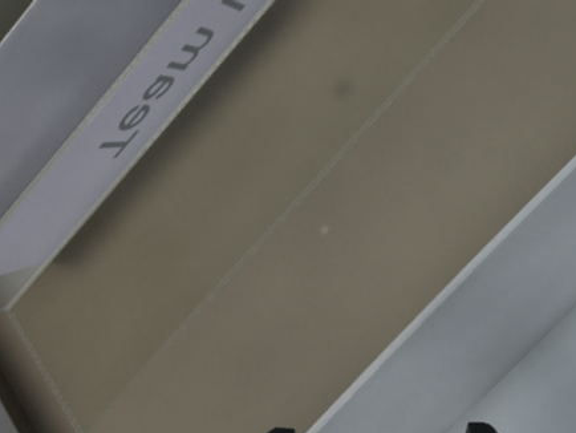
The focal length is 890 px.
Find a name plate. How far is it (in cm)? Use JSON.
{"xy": [186, 178], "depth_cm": 26.1}
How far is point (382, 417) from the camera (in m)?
0.19
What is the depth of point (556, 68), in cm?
22.0
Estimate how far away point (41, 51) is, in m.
0.24
